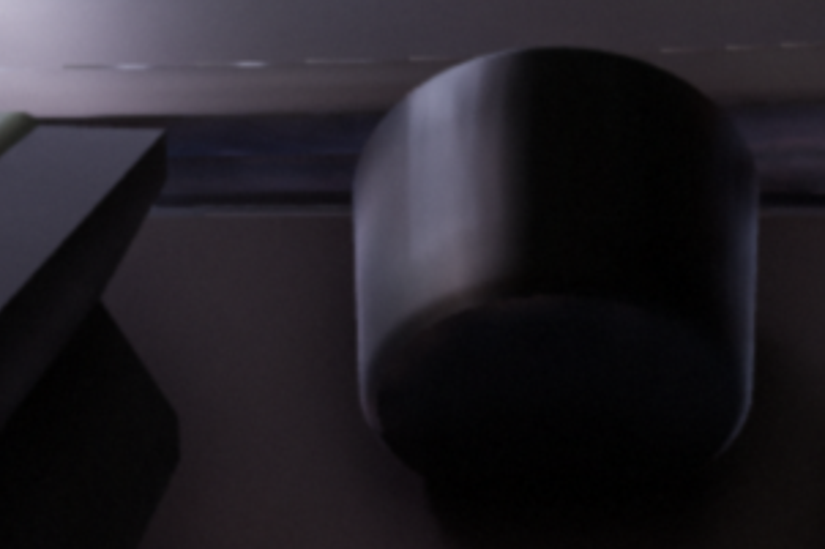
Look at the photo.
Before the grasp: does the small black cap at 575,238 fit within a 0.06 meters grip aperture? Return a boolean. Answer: true
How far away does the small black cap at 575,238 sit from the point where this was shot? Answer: 9.8 centimeters
